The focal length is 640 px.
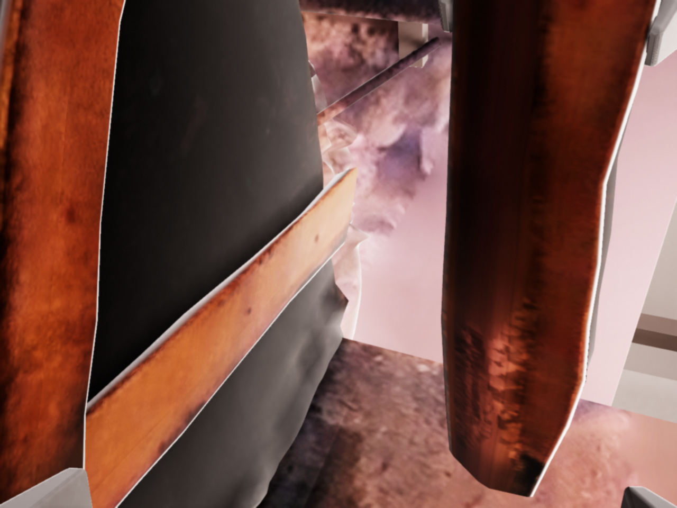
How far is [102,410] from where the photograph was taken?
0.31m

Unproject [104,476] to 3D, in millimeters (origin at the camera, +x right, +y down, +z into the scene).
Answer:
(-114, 109, 315)

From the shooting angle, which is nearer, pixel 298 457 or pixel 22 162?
pixel 22 162

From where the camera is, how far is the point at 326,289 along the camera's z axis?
0.62m

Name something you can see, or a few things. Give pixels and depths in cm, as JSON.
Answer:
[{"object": "wooden slab", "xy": [506, 143], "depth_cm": 24.2}, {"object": "long plank", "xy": [159, 409], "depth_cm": 34.9}]

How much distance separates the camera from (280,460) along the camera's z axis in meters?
0.58

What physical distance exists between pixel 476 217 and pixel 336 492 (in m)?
0.37

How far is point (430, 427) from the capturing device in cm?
60.2

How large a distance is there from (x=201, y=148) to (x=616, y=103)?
23.8cm

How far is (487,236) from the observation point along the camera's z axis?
27.6 centimetres

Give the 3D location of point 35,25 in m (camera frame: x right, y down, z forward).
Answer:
(-0.095, -0.072, 0.203)

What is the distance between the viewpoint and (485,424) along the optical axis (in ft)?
1.18

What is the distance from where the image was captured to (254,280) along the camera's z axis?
1.416ft

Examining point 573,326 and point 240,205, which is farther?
point 240,205

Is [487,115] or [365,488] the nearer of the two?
[487,115]

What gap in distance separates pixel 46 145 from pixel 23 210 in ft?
0.07

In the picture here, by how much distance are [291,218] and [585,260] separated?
0.30m

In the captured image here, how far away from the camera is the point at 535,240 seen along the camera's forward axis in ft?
0.85
